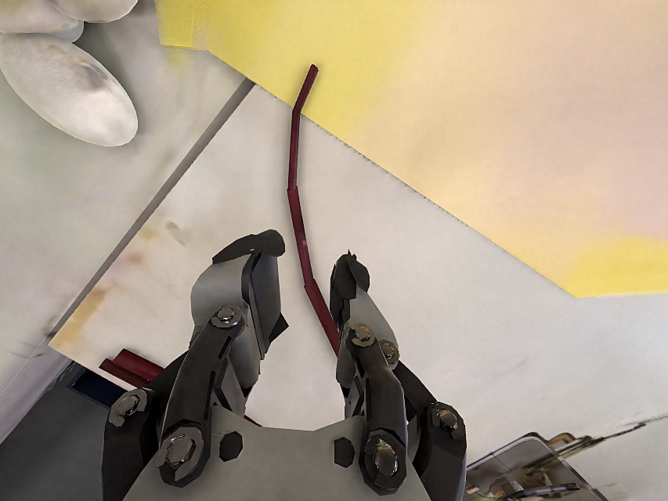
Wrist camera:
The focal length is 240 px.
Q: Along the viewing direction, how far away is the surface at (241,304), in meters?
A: 0.080 meters.
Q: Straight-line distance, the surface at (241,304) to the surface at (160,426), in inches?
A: 1.5 inches.
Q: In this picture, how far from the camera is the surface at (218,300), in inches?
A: 3.1 inches.
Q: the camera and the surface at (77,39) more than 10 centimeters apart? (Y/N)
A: Y.
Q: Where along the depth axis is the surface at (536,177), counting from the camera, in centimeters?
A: 21.6 centimeters.
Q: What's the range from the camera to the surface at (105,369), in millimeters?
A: 240 millimeters.
